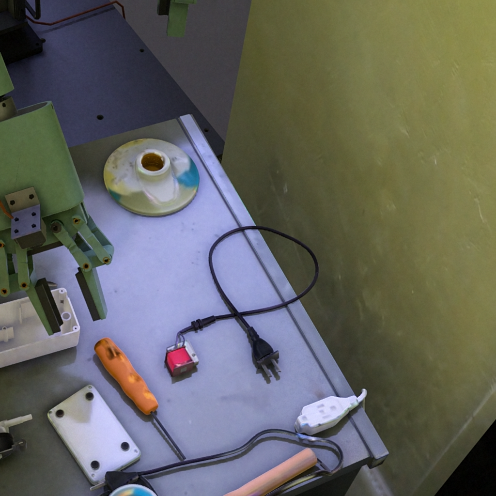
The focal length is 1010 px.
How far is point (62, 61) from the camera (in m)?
1.91
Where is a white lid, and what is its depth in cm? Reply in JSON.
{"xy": [92, 440], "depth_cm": 101.7}
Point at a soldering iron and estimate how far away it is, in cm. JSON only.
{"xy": [272, 482], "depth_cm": 100.2}
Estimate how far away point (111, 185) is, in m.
1.20
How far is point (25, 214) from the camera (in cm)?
89.5
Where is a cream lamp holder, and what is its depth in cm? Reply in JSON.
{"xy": [155, 170], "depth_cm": 121.8}
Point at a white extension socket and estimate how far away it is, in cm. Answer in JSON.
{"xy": [311, 422], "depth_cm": 104.5}
